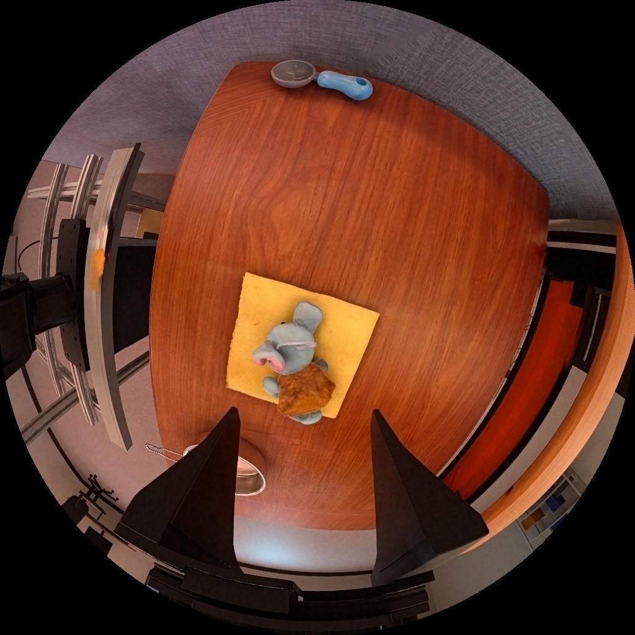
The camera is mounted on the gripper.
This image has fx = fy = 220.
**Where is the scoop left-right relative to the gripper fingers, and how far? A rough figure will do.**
Probably 2 cm left.

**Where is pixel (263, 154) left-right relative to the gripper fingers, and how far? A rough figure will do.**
Probably 3 cm left.

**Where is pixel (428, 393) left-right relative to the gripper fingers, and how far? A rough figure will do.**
Probably 12 cm right.

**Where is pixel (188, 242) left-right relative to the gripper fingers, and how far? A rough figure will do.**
Probably 10 cm left.

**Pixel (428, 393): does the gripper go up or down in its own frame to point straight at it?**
You'd move down.

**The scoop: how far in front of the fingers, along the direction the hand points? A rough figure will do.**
About 7 cm, forward only.

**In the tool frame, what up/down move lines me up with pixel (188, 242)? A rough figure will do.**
Shift 10 cm up.

